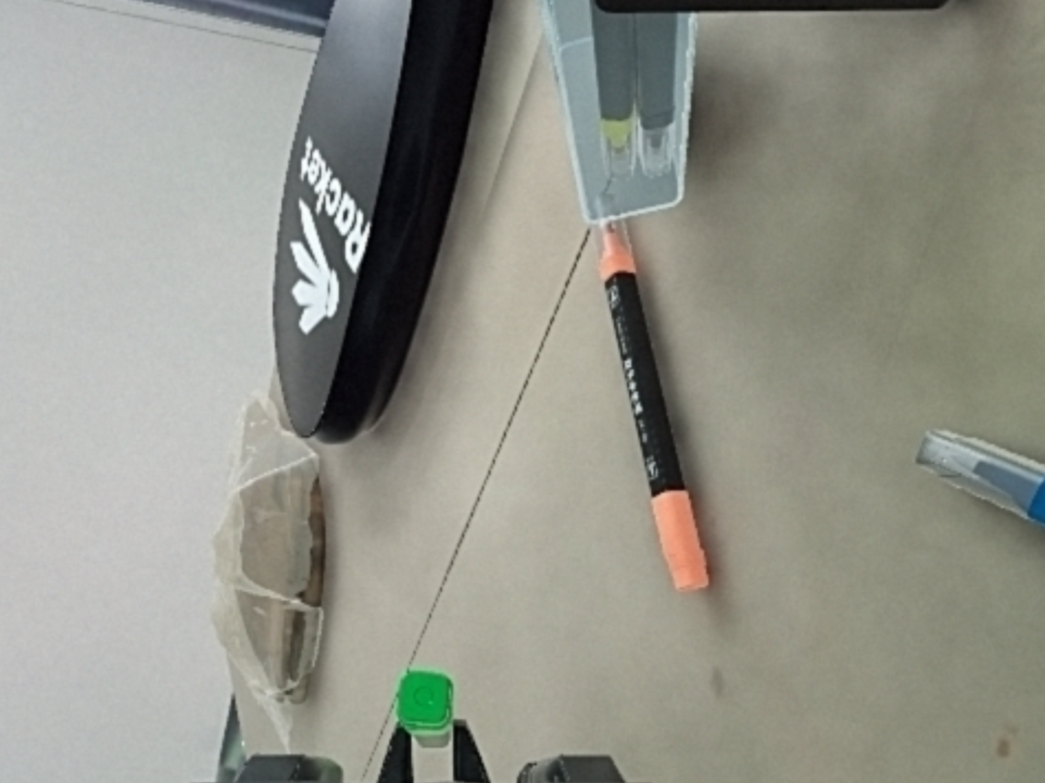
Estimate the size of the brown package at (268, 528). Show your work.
Physical size ≈ 29.0 cm
Edge pixels: (260, 705), (274, 402)
Size in the image = sqrt((274 - 260)^2 + (705 - 402)^2) = 303 px
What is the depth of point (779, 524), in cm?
24.7
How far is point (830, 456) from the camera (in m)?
0.231
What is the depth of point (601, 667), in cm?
32.7
